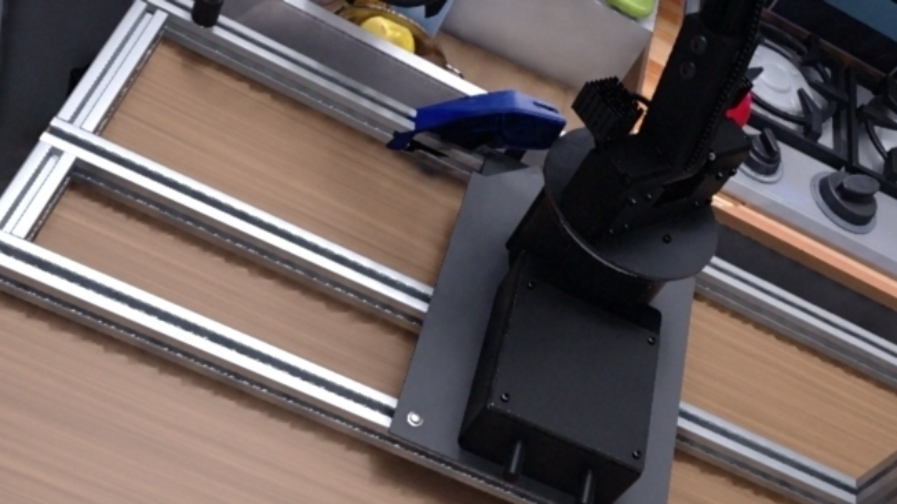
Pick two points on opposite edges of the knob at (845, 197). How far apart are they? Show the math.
Actual span: about 4.5 cm
Edges: (819, 192), (876, 203)
Span in the image = sqrt((876 - 819)^2 + (203 - 192)^2) = 58 px
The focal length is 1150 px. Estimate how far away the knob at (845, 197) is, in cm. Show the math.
Depth = focal length * actual span / span in the image = 1150 * 4.5 / 58 = 89.2 cm
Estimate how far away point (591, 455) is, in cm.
57.5
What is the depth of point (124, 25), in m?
0.657
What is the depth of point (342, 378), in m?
0.591
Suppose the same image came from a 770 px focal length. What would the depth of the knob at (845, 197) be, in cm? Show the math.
Depth = focal length * actual span / span in the image = 770 * 4.5 / 58 = 59.7 cm
